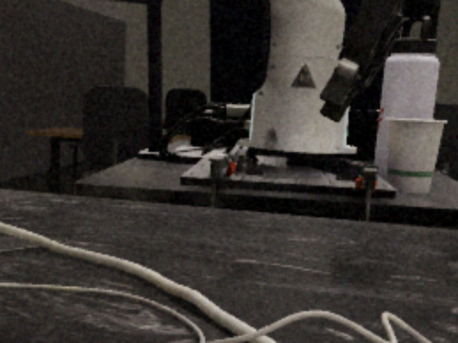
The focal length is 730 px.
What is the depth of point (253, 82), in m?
1.627
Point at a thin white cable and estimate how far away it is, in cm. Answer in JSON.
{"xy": [294, 317], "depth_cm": 33.3}
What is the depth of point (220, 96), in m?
1.665
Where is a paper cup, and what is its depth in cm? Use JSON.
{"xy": [423, 140], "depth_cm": 107.3}
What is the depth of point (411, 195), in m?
1.083
